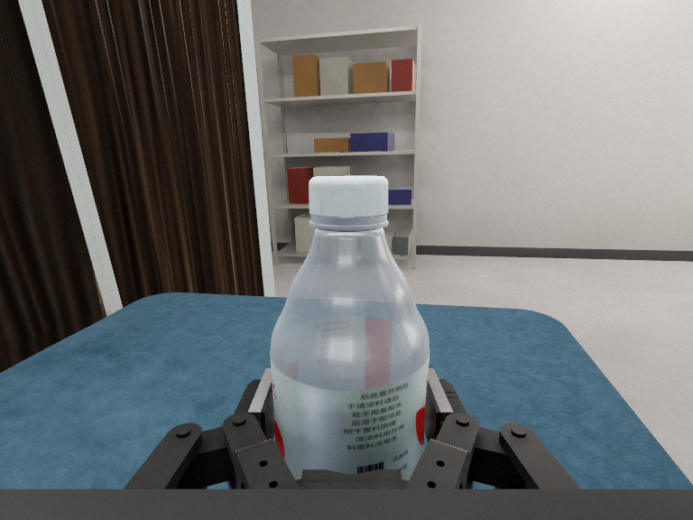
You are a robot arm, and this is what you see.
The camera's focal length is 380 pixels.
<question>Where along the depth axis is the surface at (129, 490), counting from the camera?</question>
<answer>~0.030 m</answer>
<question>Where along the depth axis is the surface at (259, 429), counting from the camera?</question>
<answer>~0.136 m</answer>
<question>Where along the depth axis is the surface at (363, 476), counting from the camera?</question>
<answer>~0.118 m</answer>
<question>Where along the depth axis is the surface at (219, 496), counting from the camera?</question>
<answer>~0.029 m</answer>
